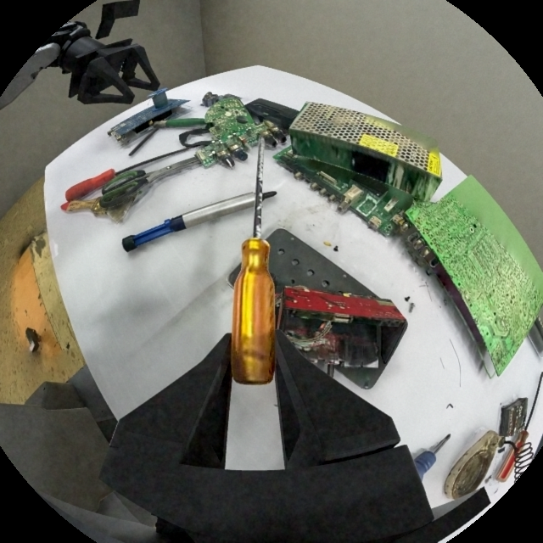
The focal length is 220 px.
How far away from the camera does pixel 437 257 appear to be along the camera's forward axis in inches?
7.79

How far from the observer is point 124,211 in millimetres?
232

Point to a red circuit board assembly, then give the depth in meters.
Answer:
(310, 310), 0.144 meters

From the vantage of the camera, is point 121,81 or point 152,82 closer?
point 121,81

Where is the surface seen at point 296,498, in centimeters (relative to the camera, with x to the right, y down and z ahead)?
(0.5, 4.4, 2.6)

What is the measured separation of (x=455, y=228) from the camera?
194 millimetres

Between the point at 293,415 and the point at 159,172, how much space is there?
0.316 meters

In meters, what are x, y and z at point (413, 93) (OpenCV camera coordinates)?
(0.708, -0.885, 0.691)

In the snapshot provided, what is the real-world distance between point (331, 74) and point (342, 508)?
1582mm

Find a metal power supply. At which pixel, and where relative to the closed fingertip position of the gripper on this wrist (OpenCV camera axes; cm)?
(329, 135), offset (7.2, -18.3, 9.2)

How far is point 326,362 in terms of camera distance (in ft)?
0.556

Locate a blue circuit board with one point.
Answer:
(137, 123)

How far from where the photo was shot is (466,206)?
0.644 feet

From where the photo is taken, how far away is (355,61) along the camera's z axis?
772mm

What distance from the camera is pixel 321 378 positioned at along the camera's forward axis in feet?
0.198

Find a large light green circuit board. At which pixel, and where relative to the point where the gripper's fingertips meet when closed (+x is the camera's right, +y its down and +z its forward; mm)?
(475, 246), offset (251, -66, 72)

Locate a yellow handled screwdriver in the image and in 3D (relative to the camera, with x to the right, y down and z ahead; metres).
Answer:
(260, 297), at (-0.006, 0.013, 0.108)

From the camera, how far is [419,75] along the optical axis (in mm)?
593

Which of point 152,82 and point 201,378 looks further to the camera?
point 152,82

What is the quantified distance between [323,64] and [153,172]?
4.560ft

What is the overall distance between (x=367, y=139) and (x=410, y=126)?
110.2 centimetres

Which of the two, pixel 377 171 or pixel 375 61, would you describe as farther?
pixel 375 61
